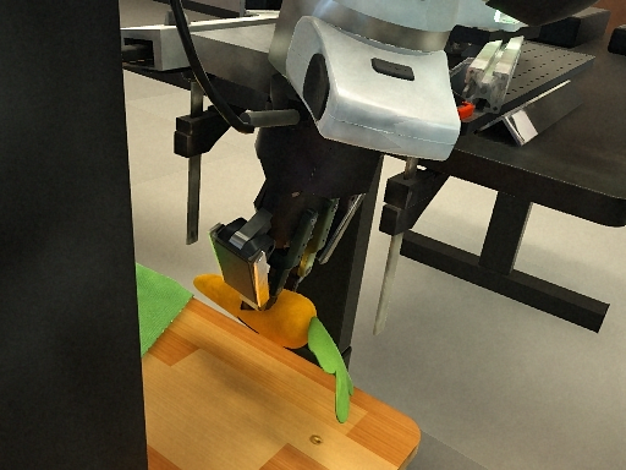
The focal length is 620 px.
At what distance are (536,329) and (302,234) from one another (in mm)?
1386

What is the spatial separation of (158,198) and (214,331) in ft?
5.244

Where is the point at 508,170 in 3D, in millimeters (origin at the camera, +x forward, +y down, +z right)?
(515, -54, 163)

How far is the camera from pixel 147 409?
1.336 feet

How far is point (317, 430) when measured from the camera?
0.409 metres

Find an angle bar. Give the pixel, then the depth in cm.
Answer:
[549, 102], 66.6 cm

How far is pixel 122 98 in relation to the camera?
0.174 metres

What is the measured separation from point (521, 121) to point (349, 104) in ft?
1.237

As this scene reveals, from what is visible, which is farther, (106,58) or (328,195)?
(328,195)

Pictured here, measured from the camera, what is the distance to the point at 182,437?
389 millimetres

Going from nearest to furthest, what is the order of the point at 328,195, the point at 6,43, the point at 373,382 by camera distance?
the point at 6,43, the point at 328,195, the point at 373,382

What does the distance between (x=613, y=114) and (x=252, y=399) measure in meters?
0.556

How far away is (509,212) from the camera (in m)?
1.653

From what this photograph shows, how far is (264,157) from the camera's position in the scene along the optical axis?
13.71 inches

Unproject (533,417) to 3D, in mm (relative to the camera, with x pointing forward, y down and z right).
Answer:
(1301, 385, 465)

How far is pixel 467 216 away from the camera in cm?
220.7

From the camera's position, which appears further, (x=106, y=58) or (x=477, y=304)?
(x=477, y=304)

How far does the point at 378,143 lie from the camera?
0.268 meters

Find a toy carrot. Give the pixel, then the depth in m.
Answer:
[289,313], 0.407 m
